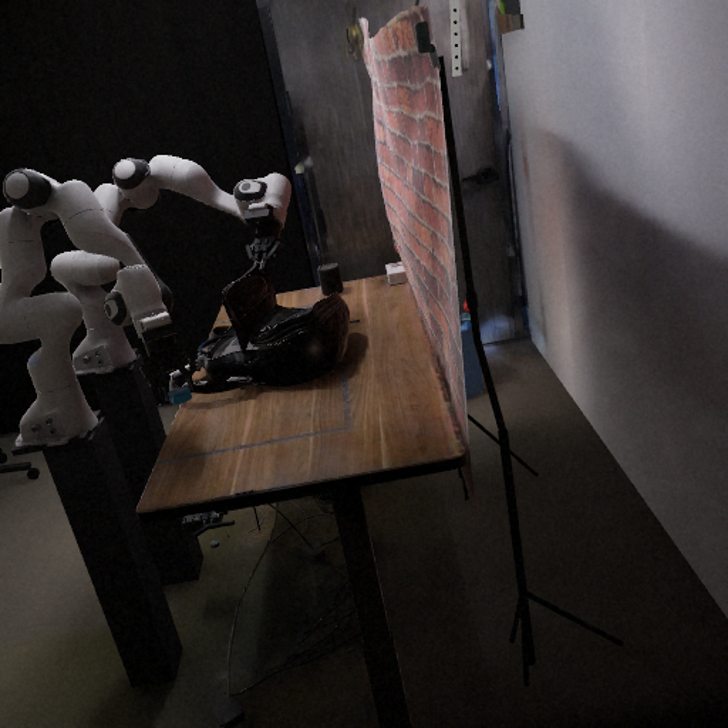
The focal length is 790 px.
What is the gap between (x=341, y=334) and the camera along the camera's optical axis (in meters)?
2.326

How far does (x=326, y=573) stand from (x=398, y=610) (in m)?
0.356

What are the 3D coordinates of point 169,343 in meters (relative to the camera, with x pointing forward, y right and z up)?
(1.954, -0.479, 0.051)

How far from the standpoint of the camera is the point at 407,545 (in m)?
2.915

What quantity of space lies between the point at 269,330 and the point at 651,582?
144.2 centimetres

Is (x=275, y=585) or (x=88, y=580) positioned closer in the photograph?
(x=275, y=585)

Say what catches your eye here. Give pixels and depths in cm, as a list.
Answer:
- black backpack (292, 353): 220.2 cm
- dark cylinder (333, 270): 293.0 cm

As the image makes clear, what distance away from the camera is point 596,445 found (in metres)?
3.318

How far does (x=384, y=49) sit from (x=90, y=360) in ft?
4.490

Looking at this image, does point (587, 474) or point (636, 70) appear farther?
point (587, 474)

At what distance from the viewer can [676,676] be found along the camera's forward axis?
2158mm

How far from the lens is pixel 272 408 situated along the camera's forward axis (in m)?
2.124

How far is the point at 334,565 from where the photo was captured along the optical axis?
2.882m

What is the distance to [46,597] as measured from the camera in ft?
9.883

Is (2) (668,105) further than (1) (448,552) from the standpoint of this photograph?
No

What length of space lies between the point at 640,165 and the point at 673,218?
254 mm

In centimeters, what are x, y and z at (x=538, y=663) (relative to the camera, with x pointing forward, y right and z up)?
(228.6, 50.3, -86.5)

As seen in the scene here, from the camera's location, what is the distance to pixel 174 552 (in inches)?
113.91
